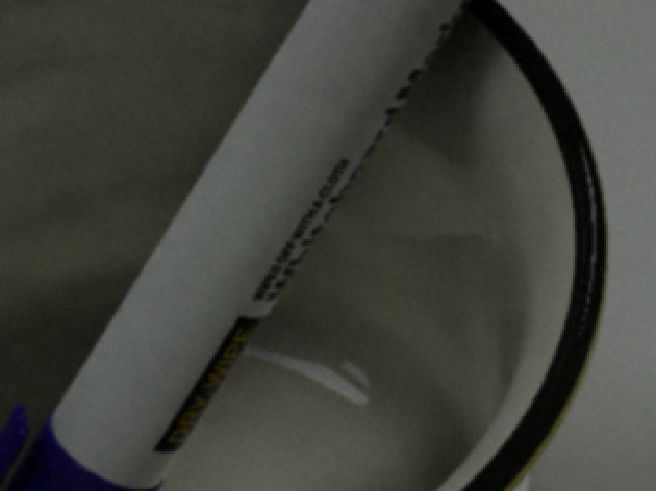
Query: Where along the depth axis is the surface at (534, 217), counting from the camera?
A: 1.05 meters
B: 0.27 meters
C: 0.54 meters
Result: B: 0.27 meters
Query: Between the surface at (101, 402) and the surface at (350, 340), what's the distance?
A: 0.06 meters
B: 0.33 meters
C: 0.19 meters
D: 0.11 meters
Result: A: 0.06 meters
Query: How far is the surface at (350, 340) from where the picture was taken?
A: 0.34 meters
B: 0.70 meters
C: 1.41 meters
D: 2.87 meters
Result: A: 0.34 meters
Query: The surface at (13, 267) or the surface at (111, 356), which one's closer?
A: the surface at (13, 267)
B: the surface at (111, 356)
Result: B: the surface at (111, 356)
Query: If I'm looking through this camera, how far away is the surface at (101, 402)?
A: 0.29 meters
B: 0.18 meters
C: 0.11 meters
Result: A: 0.29 meters
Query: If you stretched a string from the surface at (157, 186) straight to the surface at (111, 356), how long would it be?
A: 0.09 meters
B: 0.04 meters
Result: B: 0.04 meters
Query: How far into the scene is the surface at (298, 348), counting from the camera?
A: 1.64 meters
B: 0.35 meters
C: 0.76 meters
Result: B: 0.35 meters
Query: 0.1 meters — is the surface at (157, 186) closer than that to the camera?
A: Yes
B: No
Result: B: No
